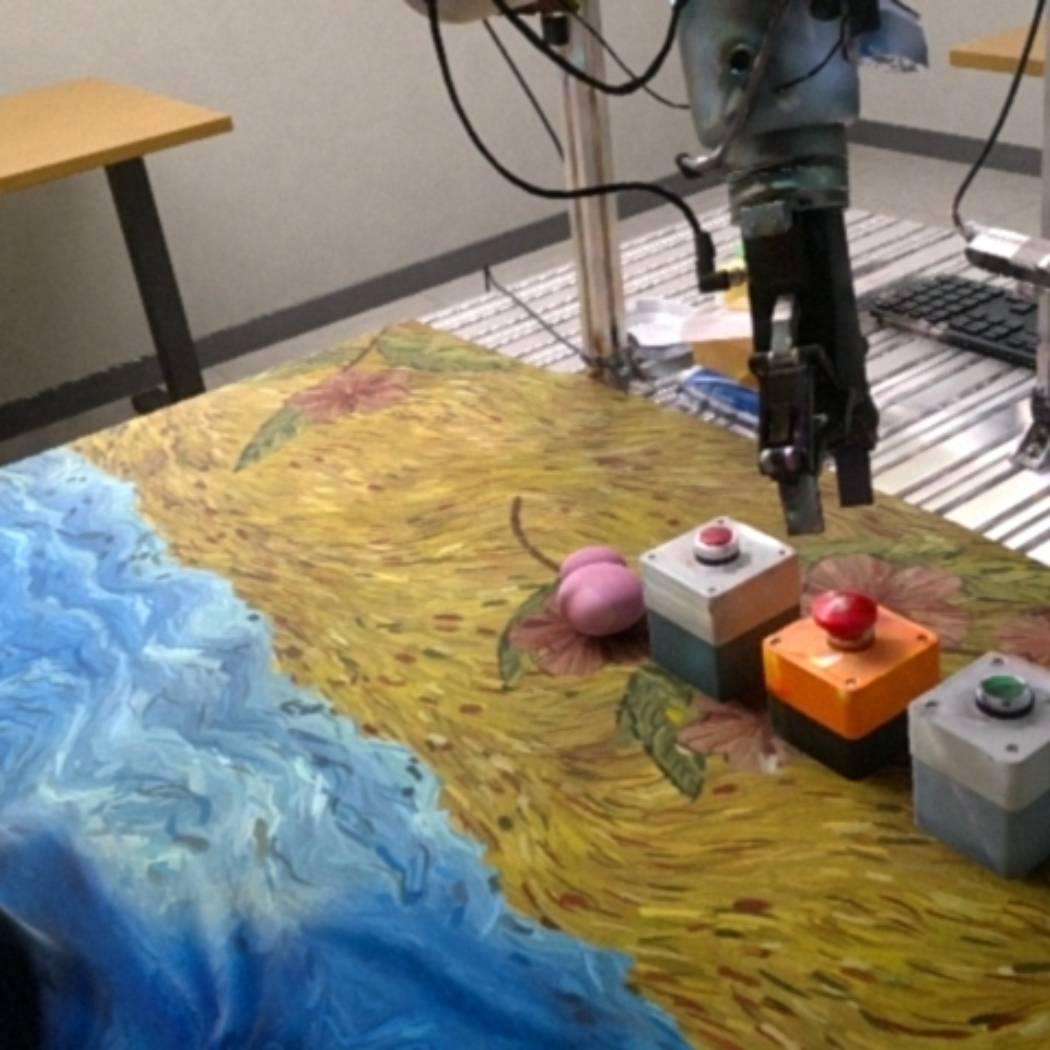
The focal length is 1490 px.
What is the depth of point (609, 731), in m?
0.927
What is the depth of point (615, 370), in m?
1.380
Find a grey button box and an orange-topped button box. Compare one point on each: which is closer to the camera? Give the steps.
Grey button box: at (1020, 779), depth ≈ 74.2 cm
Orange-topped button box: at (832, 652), depth ≈ 86.0 cm
Depths: 74.2 < 86.0
Closer to the camera: grey button box
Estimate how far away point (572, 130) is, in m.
1.281
